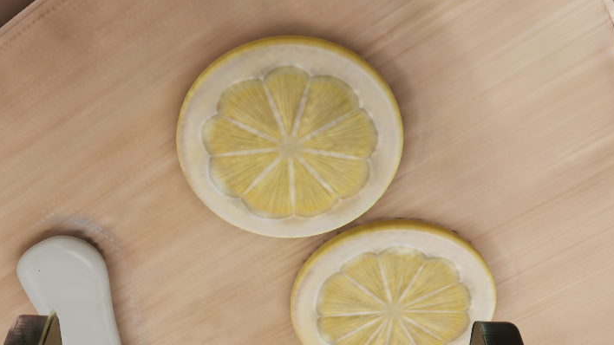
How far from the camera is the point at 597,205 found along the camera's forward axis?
22.7 centimetres

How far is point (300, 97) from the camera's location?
0.202 metres

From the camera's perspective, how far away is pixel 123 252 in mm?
231

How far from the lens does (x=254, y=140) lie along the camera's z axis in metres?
0.208

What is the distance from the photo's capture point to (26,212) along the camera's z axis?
0.731ft

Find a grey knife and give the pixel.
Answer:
(86, 315)

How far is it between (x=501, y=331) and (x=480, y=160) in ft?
0.275

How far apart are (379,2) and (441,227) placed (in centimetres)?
6.8

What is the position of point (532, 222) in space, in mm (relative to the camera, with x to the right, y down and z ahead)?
(63, 14, 230)

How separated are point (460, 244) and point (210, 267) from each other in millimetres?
72

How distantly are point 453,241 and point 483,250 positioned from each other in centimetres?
1.3

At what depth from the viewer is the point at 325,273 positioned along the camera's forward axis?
9.10 inches

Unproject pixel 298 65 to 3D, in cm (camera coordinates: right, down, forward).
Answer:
(-0.2, -2.6, 19.8)

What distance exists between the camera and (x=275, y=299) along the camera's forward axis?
0.242m

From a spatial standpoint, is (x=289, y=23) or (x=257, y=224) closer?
(x=289, y=23)

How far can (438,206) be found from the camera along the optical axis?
0.741 feet

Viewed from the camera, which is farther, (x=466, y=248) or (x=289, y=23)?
(x=466, y=248)
